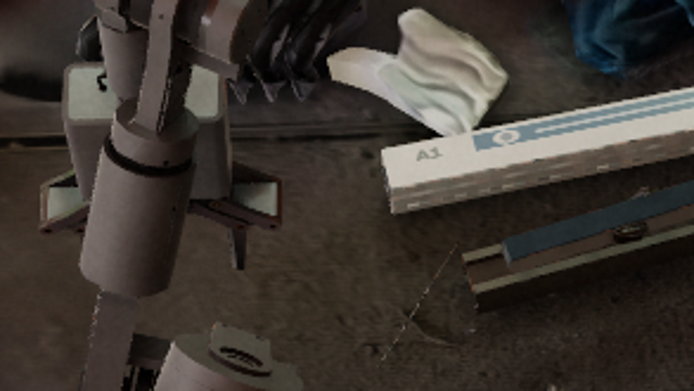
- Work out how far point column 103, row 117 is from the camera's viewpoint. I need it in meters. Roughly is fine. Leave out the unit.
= 2.8
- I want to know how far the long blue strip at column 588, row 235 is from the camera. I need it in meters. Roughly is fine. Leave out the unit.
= 3.1
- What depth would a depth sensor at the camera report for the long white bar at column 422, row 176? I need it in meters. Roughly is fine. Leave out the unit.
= 3.1
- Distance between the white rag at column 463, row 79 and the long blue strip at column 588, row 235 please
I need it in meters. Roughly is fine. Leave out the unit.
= 0.2
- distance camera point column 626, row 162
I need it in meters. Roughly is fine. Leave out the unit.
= 3.2
